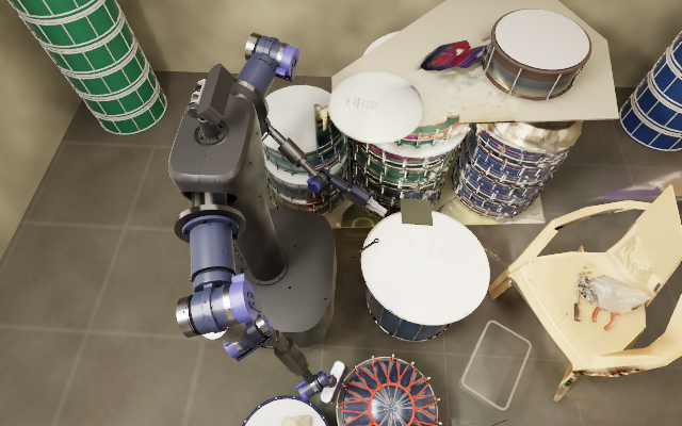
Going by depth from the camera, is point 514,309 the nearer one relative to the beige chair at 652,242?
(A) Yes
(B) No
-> B
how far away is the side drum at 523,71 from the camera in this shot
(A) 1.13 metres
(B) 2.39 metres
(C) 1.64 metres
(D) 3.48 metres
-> C
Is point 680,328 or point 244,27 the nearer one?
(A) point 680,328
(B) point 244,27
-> A
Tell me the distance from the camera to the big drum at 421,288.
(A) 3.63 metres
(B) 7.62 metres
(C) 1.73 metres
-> C
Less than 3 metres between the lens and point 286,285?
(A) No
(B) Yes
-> B
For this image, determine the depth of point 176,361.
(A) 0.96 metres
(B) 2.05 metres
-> B
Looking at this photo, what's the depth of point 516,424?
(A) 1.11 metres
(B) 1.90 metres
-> B
